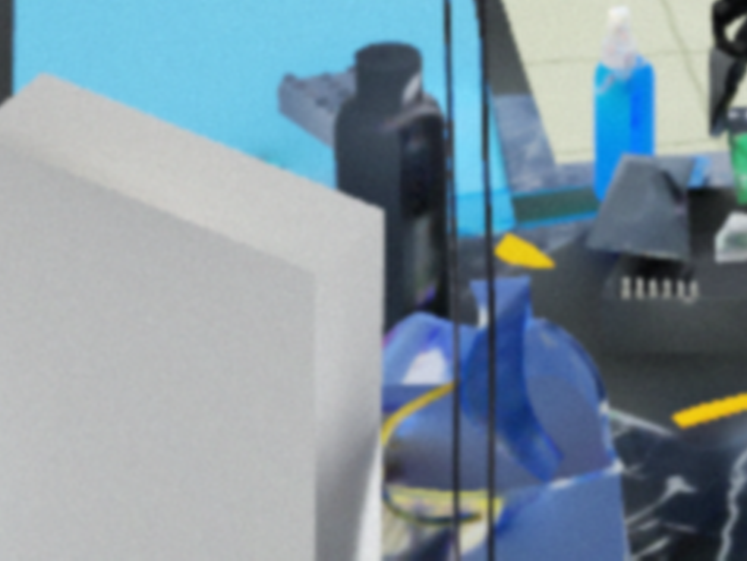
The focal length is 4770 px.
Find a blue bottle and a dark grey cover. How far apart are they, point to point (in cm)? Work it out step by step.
Blue bottle: at (631, 124), depth ≈ 287.3 cm
Dark grey cover: at (641, 206), depth ≈ 279.7 cm
Gap across the image ≈ 4.6 cm
Depth gap = 287.3 - 279.7 = 7.6 cm
Straight-line distance = √(gap across the image² + depth gap²) = √(4.6² + 7.6²) = 8.9 cm
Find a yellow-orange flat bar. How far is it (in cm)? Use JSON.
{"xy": [698, 411], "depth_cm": 267.2}
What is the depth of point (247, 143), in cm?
296.3
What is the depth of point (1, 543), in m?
2.215
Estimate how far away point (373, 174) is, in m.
2.676
